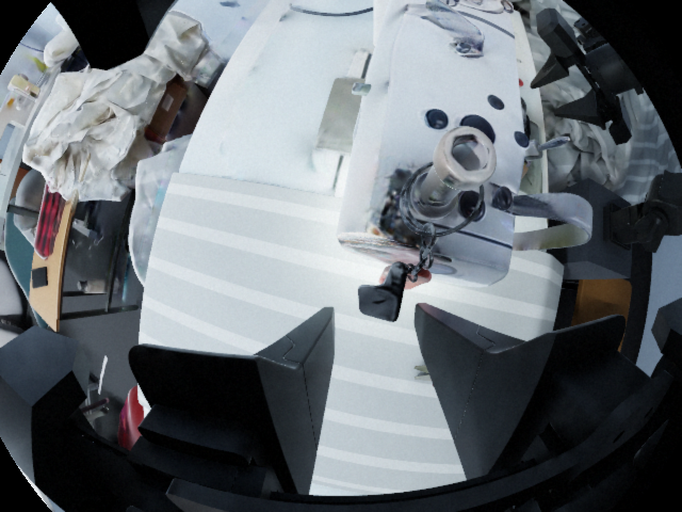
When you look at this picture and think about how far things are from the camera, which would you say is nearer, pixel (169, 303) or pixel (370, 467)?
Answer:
pixel (370, 467)
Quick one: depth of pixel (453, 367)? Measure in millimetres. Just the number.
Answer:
70
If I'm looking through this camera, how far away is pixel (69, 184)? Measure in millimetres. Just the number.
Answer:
585
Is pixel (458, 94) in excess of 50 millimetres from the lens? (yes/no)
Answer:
yes
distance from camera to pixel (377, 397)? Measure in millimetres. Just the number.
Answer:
289
